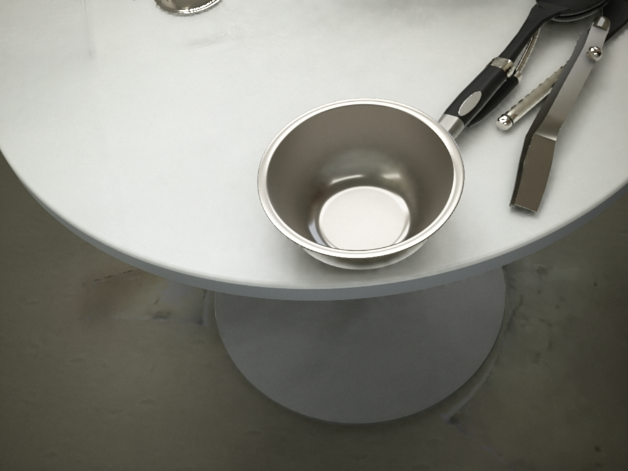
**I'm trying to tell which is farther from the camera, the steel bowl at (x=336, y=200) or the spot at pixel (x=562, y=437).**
the spot at pixel (x=562, y=437)

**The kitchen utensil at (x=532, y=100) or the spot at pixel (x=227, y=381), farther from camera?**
the spot at pixel (x=227, y=381)

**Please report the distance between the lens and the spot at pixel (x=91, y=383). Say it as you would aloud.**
one hundred fifty centimetres

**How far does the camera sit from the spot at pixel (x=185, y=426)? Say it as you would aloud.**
one hundred forty-three centimetres

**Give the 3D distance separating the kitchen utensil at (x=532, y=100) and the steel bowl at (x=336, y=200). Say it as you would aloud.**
twenty-four centimetres

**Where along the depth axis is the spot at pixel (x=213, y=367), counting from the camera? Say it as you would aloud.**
one hundred fifty centimetres

